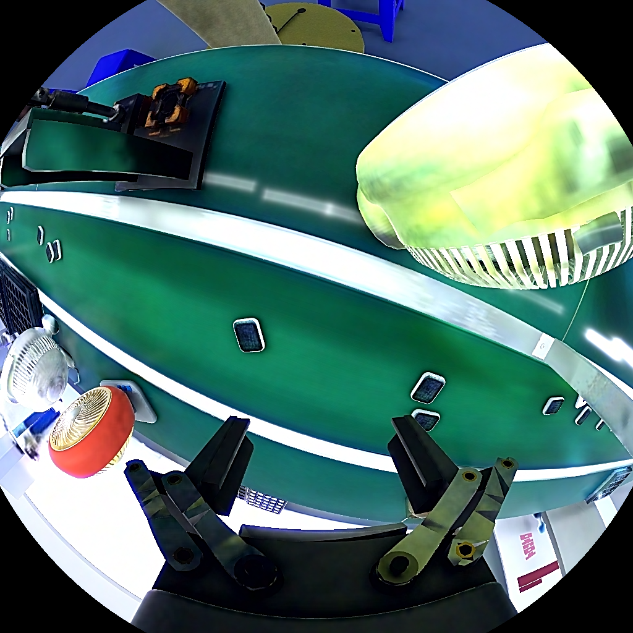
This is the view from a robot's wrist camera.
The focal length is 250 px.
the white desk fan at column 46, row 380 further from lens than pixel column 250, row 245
yes
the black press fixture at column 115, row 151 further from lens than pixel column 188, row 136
no
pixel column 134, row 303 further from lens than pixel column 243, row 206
yes
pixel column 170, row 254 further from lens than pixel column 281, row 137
yes
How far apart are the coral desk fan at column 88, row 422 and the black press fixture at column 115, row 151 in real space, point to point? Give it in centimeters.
roughly 45.5 cm
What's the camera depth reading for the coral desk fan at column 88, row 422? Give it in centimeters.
roughly 29.3 cm
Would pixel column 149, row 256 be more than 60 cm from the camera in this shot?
no
